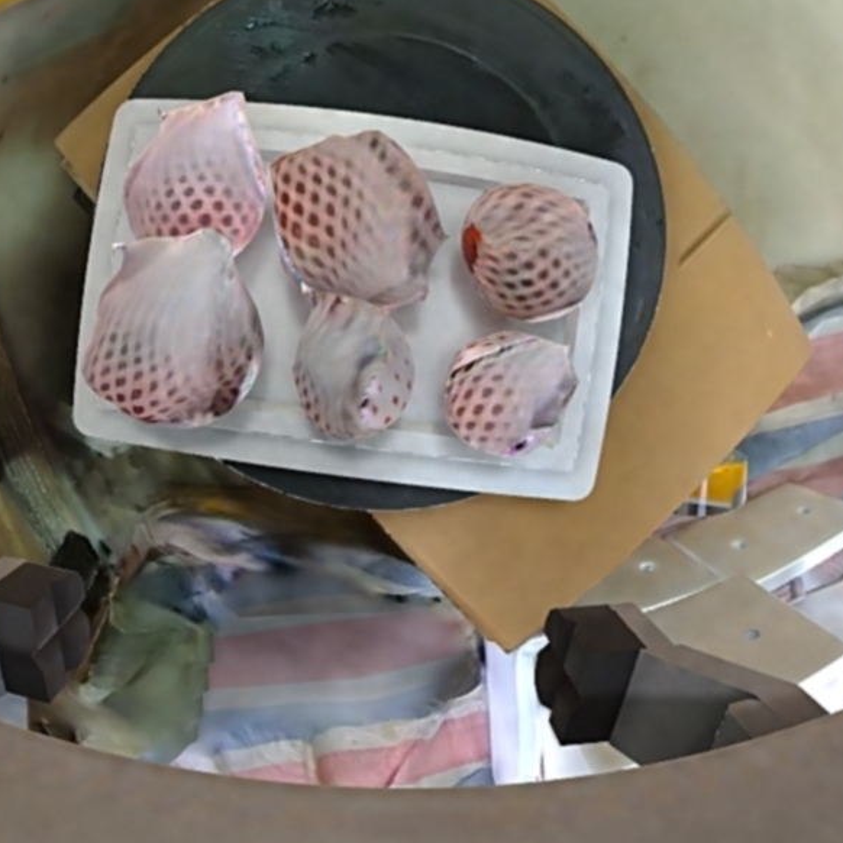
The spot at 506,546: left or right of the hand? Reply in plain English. Right, that's it.
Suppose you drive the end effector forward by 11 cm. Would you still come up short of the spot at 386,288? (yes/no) Yes.
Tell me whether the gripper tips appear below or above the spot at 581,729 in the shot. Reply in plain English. In the shot, the gripper tips are above the spot at 581,729.
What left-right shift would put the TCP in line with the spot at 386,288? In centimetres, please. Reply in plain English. 2.1 cm to the right, approximately.
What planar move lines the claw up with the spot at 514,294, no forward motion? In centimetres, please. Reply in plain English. Go 8.5 cm to the right and 6.4 cm up.
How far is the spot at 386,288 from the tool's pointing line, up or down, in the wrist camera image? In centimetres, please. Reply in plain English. Just 6.6 cm up.
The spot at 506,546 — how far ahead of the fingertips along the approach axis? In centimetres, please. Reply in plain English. Roughly 28.3 cm.
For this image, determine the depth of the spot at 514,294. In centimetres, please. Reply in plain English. I'd estimate 26.3 cm.
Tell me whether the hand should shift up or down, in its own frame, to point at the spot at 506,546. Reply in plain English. In the tool frame, pointing straight at the spot at 506,546 requires the gripper to move down.
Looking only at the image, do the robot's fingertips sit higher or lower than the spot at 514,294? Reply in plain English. In the image, the robot's fingertips appear lower than the spot at 514,294.
